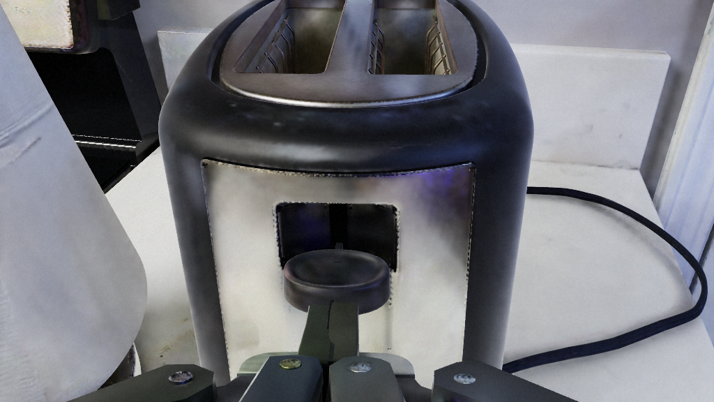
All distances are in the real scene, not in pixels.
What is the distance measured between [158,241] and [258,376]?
1.264ft

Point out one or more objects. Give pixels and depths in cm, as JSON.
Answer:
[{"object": "toaster power cord", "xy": [687, 317], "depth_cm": 36.7}]

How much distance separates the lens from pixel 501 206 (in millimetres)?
202

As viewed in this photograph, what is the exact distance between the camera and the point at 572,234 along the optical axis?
1.509ft

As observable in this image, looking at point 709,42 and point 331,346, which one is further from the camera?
point 709,42

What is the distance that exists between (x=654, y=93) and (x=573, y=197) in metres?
0.120

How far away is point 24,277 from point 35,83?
0.089 meters

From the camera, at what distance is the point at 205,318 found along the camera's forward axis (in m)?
0.236

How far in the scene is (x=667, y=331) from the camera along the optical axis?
0.368m

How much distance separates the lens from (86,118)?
58.5 cm

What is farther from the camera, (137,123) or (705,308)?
(705,308)

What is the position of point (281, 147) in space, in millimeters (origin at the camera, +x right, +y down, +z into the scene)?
(-24, -17, 182)

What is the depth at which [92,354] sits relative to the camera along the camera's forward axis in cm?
29.5

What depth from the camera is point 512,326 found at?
0.373m

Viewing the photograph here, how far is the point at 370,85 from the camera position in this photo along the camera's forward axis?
0.210 metres

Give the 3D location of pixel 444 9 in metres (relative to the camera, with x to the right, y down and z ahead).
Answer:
(0.047, -0.102, 0.305)

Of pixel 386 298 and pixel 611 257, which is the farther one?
pixel 611 257

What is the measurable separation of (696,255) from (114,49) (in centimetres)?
62.1
